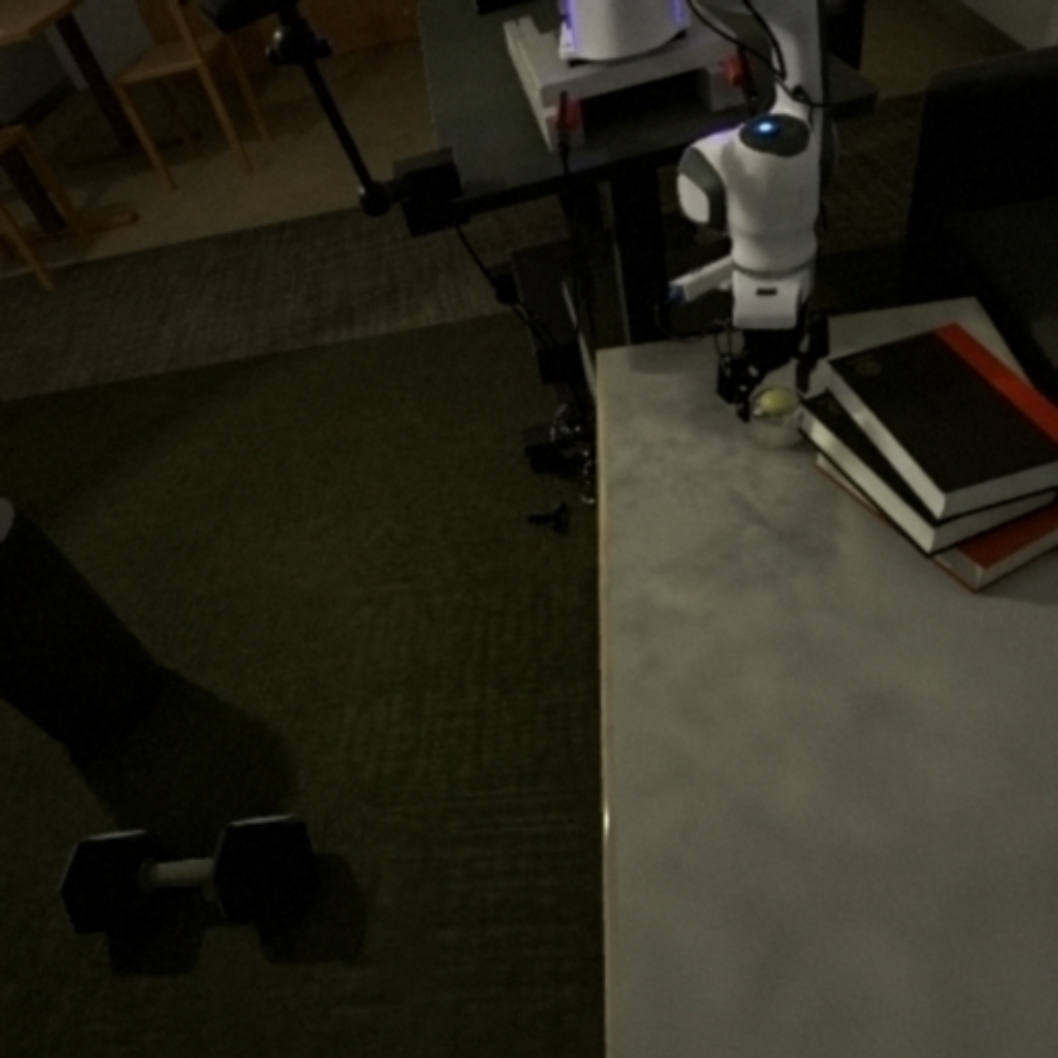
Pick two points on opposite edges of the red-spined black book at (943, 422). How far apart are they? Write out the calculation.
Physical size ≈ 17.0 cm
Endpoints: (889, 468), (1010, 368)
Size in the image = √((1010 − 889)² + (468 − 368)²) = 157 px
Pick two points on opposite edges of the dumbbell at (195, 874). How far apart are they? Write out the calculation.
Physical size ≈ 35.3 cm
Endpoints: (58, 889), (313, 863)
Size in the image = √((313 − 58)² + (889 − 863)²) = 256 px
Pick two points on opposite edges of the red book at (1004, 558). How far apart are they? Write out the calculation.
Physical size ≈ 4.9 cm
Endpoints: (994, 532), (1011, 574)
Size in the image = √((1011 − 994)² + (574 − 532)²) = 45 px
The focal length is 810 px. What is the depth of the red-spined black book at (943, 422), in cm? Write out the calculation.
Distance from the camera = focal length × physical size / size in the image = 810 × 17.0 / 157 = 87.7 cm
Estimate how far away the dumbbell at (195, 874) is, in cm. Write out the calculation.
Distance from the camera = focal length × physical size / size in the image = 810 × 35.3 / 256 = 111.7 cm
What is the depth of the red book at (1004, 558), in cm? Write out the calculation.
Distance from the camera = focal length × physical size / size in the image = 810 × 4.9 / 45 = 88.2 cm
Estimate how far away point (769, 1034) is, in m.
0.607
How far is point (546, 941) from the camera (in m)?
1.099
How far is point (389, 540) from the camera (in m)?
1.709
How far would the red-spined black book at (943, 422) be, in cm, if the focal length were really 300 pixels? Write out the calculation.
Distance from the camera = focal length × physical size / size in the image = 300 × 17.0 / 157 = 32.5 cm
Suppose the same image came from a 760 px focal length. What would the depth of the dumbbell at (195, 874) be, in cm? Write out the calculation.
Distance from the camera = focal length × physical size / size in the image = 760 × 35.3 / 256 = 104.8 cm
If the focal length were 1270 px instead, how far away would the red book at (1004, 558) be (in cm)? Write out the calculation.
Distance from the camera = focal length × physical size / size in the image = 1270 × 4.9 / 45 = 138.3 cm
